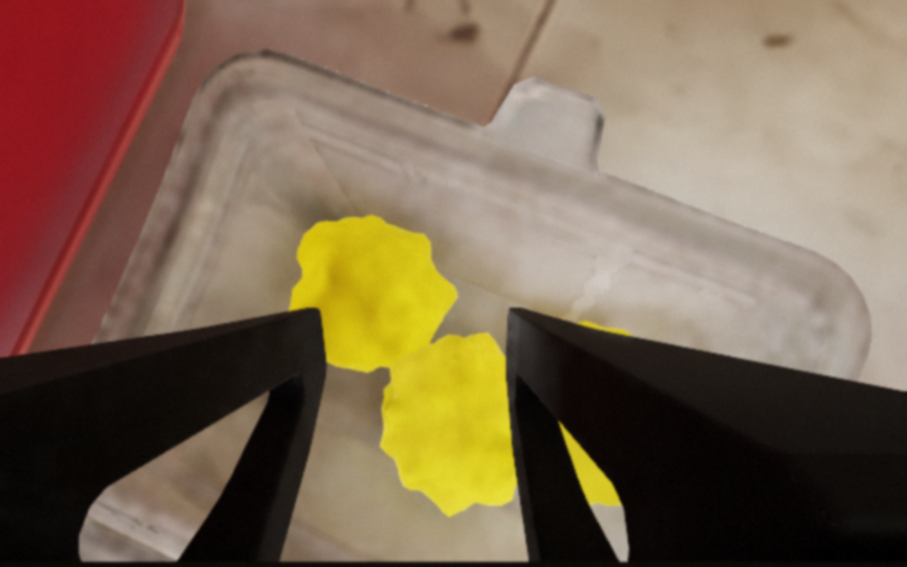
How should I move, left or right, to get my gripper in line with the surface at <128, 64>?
left
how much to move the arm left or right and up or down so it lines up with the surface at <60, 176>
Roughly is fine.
left: 0.10 m, up: 0.02 m
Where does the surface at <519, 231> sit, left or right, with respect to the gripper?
right
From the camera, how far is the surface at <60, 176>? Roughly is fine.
about 0.13 m
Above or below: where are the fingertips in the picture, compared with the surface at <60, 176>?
below
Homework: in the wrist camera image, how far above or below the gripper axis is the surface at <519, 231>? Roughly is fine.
up: 0.01 m
